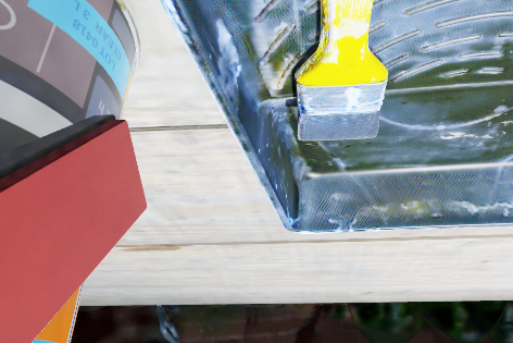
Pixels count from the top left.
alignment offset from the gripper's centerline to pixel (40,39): Left by 10.2 centimetres, up by 2.0 centimetres.
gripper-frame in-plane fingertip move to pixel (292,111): Left by 1.8 centimetres, down by 3.4 centimetres.
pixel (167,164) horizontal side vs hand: Left.
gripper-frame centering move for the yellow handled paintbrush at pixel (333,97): Right by 0.6 centimetres, down by 1.1 centimetres.
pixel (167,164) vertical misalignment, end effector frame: Down by 9.3 centimetres.
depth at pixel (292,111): 28.0 centimetres.
